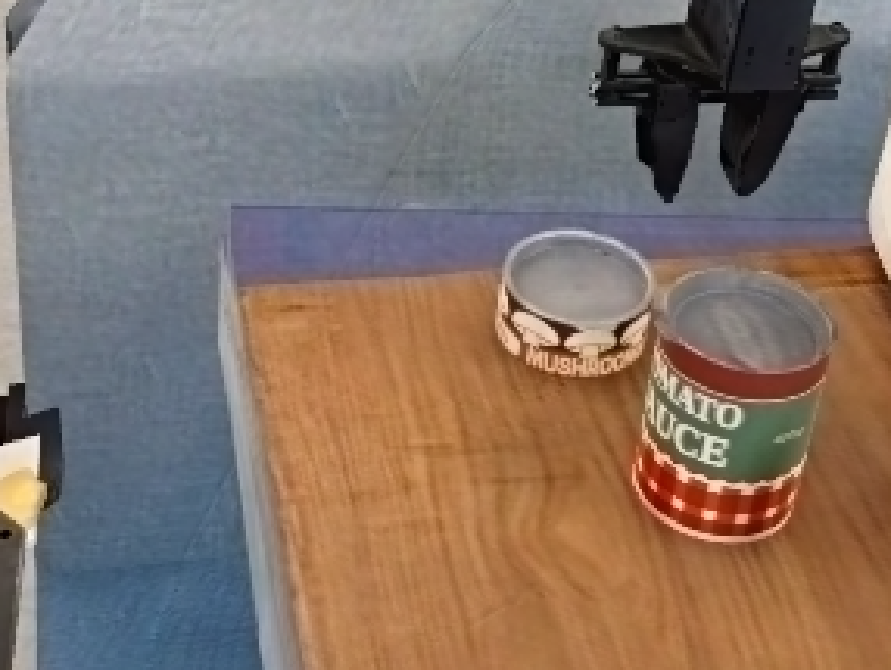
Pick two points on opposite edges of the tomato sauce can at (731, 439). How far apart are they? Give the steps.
Actual size: about 6.2 cm
Edges: (642, 423), (806, 453)
Size in pixels = sqrt((806 - 642)^2 + (453 - 423)^2) = 167 px
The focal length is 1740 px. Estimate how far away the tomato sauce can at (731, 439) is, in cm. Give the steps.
Depth = focal length * actual size / size in pixels = 1740 * 6.2 / 167 = 64.6 cm
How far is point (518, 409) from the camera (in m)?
0.719
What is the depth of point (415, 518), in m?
0.661
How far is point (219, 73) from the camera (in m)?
0.825
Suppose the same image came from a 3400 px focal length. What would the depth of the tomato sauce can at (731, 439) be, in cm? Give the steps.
Depth = focal length * actual size / size in pixels = 3400 * 6.2 / 167 = 126.2 cm
